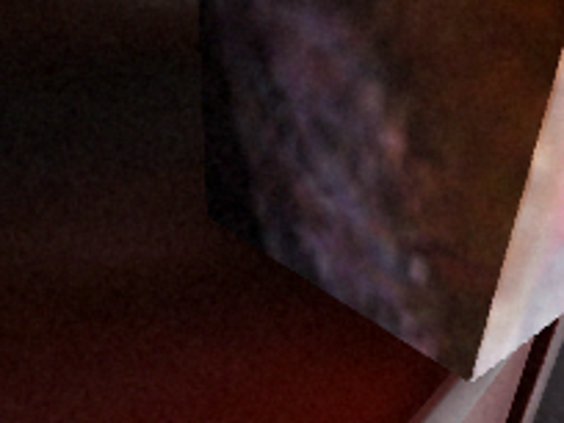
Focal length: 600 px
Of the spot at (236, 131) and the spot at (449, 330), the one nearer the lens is the spot at (449, 330).
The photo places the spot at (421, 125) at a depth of six centimetres.
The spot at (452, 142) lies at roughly six centimetres from the camera.
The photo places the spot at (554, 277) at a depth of seven centimetres.
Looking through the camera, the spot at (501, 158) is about six centimetres away.
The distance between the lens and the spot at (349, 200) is seven centimetres.
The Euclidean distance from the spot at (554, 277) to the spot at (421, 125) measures three centimetres.
